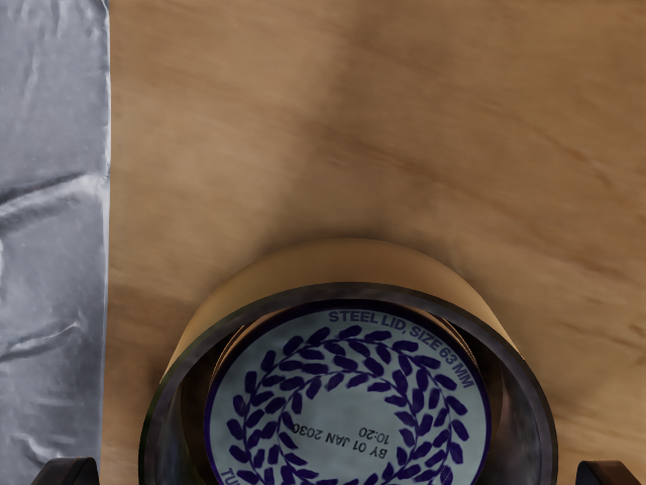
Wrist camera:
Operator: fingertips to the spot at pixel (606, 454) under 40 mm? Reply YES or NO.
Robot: NO
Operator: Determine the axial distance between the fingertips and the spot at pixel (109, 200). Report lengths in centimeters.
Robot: That'd be 2 cm.
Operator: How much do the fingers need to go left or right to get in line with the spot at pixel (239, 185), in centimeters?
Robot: 2 cm left, more or less.
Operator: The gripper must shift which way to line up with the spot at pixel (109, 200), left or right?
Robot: From what I can see, left.
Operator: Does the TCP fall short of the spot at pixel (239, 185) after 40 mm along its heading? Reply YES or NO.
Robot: NO
